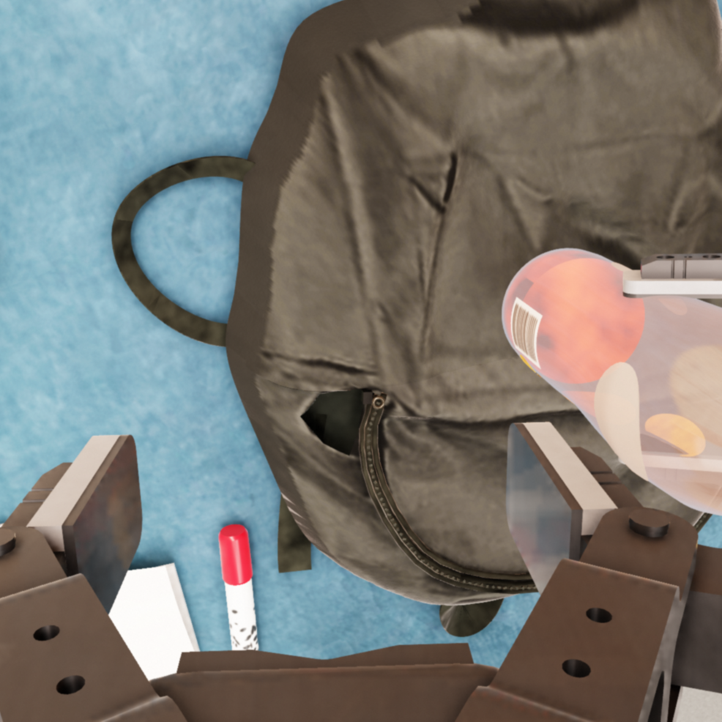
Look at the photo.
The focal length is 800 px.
which way to nudge the arm for point <404, 78>, left or right
right
From the fingertips, how would one move along the gripper's axes to arrive at point <490, 200>?
10.6 cm right; 1.7 cm up; 36.1 cm forward
Is point <443, 413> right of the gripper or left of it?
right
